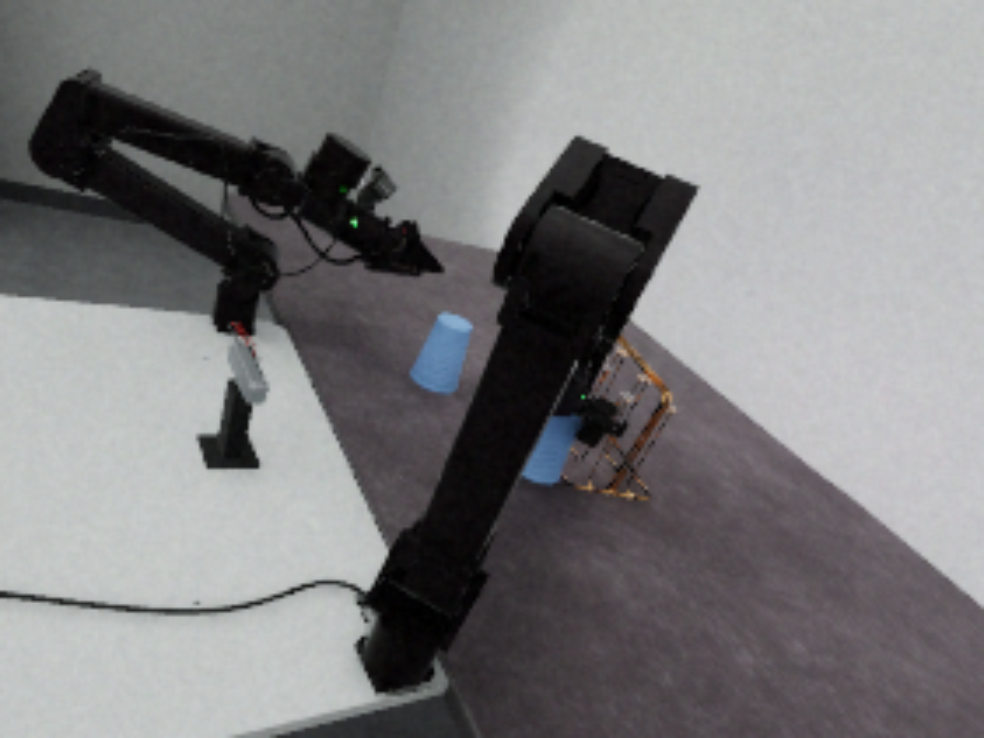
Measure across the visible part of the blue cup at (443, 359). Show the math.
True span ≈ 12.3 cm
Opposite edges: (428, 391), (464, 318)
Apparent span = √((464 - 428)² + (391 - 318)²) = 81 px
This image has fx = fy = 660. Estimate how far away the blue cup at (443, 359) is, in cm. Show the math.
Depth = focal length × true span / apparent span = 660 × 12.3 / 81 = 100.2 cm
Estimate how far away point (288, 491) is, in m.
0.73
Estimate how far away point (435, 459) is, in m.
0.87
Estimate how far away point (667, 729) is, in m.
0.62
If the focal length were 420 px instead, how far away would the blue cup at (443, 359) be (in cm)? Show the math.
Depth = focal length × true span / apparent span = 420 × 12.3 / 81 = 63.8 cm
